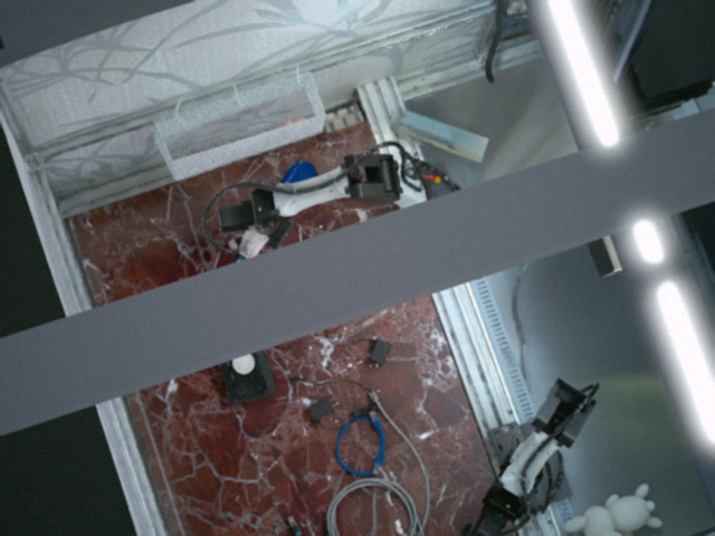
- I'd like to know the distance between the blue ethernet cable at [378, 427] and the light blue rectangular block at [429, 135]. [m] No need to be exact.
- 0.7 m
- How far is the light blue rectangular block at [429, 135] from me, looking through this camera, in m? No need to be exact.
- 4.4 m
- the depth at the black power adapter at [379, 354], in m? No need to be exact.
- 4.3 m
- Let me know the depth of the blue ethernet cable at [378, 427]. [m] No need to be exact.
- 4.3 m
